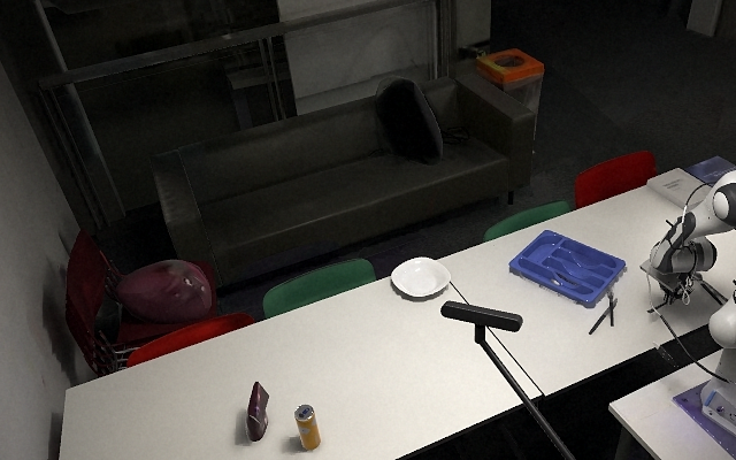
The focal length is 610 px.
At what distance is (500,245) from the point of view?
2.51 meters

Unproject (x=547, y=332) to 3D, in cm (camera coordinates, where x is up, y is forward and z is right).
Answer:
(-35.6, 211.7, 62.2)

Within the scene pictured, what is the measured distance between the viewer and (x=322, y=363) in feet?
6.89

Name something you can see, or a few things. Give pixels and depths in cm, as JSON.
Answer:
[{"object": "white bowl", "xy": [404, 277], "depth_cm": 239.5}, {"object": "blue cutlery tray", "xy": [564, 261], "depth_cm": 239.9}, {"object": "orange can", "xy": [308, 435], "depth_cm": 178.8}, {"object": "dark red package", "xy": [253, 428], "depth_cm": 184.0}]

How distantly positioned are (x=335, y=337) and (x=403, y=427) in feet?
1.48

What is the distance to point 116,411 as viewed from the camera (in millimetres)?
2020

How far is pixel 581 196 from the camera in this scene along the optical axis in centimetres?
286.8

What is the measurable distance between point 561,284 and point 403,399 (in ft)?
2.55

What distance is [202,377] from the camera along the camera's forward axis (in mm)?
2100

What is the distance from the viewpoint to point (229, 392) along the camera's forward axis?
2.04 m

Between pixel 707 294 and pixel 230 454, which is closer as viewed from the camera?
pixel 230 454

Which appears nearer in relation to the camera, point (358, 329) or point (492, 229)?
point (358, 329)

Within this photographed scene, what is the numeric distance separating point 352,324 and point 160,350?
71.1 cm

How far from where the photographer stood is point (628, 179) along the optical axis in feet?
9.77

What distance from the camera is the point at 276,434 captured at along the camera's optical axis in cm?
189.2

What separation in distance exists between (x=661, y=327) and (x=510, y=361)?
54.5cm

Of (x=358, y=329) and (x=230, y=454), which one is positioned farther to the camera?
(x=358, y=329)

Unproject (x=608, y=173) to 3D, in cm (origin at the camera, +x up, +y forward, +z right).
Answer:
(27.3, 293.2, 115.3)
